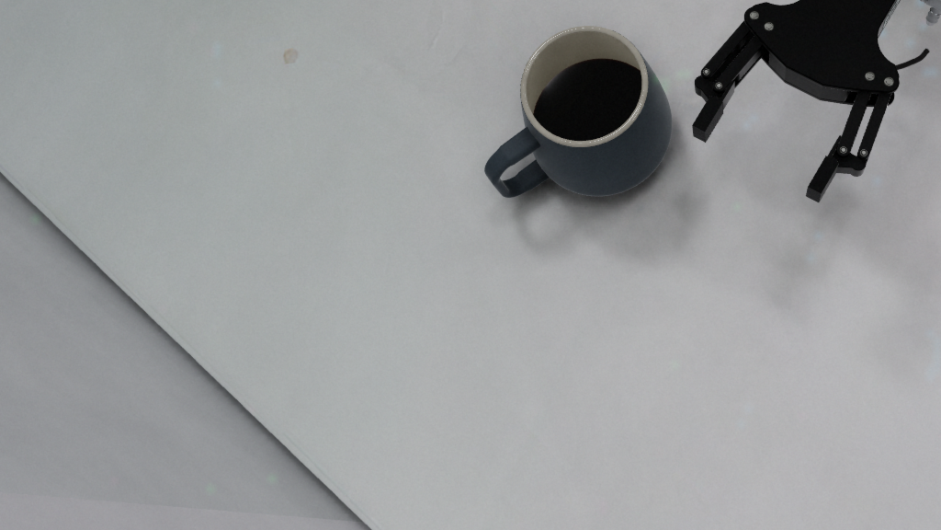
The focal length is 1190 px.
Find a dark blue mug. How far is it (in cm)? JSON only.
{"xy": [606, 139], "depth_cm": 68.7}
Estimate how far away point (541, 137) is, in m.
0.700
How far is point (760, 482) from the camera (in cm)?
70.8
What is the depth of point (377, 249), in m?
0.785
